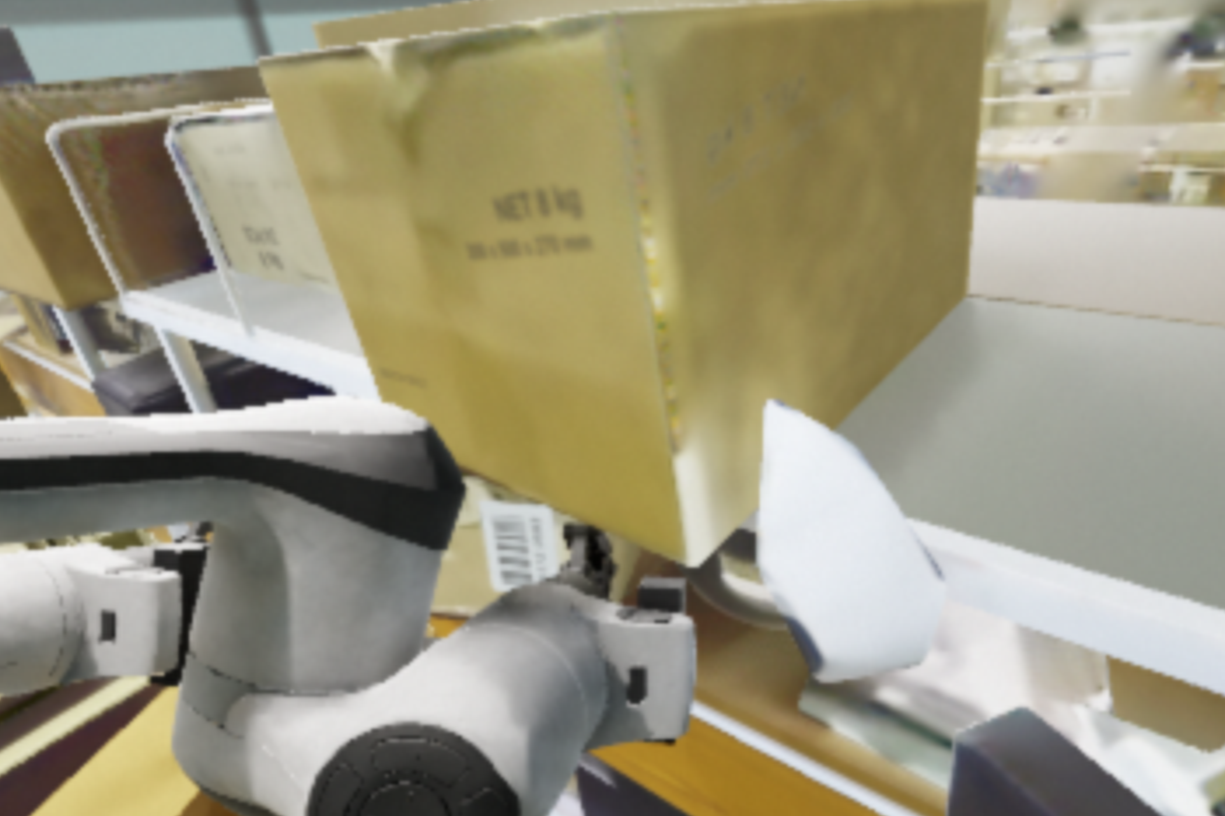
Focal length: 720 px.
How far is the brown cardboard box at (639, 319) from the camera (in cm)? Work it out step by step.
Actual size: about 27.0 cm
Opposite edges: (622, 11), (652, 553)
Size in pixels = sqrt((652 - 622)^2 + (553 - 11)^2) = 543 px
Depth = focal length * actual size / size in pixels = 720 * 27.0 / 543 = 35.8 cm
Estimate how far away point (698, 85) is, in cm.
32.2
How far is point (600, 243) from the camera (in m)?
0.334
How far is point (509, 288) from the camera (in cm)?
39.1
